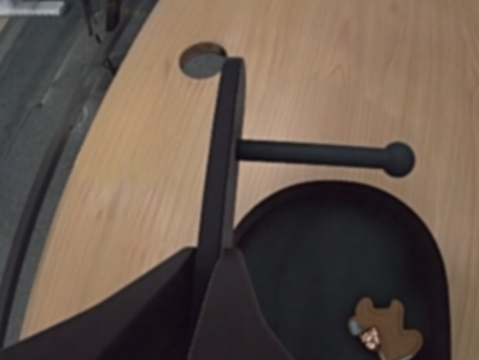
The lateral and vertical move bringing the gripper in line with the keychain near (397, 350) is 10 centimeters right and 15 centimeters down.
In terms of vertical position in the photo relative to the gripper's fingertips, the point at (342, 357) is further down.
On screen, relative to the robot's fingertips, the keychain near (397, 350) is lower.
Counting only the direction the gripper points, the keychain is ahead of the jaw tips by 8 centimeters.
